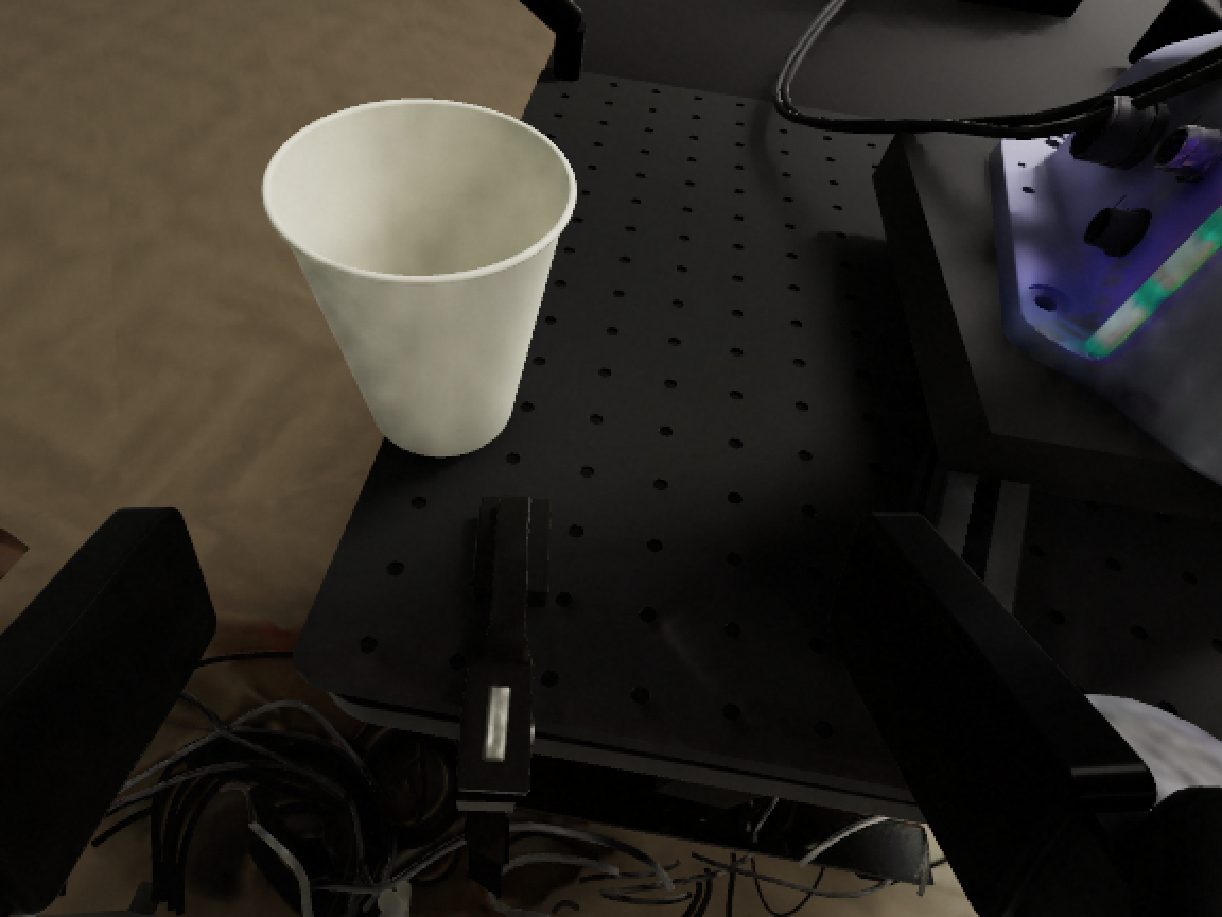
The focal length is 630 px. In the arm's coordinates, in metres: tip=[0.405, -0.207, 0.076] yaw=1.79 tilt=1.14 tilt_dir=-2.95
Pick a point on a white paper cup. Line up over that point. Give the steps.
White paper cup: pixel (385, 219)
Going straight down, the gripper lands at: (507, 676)
Gap right in the image ≈ -0.051 m
Gap up in the image ≈ 0.159 m
Image right, in the arm's axes = (cos(yaw), sin(yaw)) = (cos(1.79), sin(1.79)) = (-0.217, 0.976)
Image up, in the arm's axes = (-sin(yaw), cos(yaw)) = (-0.976, -0.217)
Move = gap right × image right + gap up × image up = -0.051 × (-0.217, 0.976) + 0.159 × (-0.976, -0.217) = (-0.144, -0.084) m
Target = tip + move = (0.405, -0.207) + (-0.144, -0.084) = (0.261, -0.291) m
Length of the move = √((-0.144)² + (-0.084)²) = 0.167 m
Lined up before moving (within 0.02 m)? 0.167 ≥ 0.02, so no
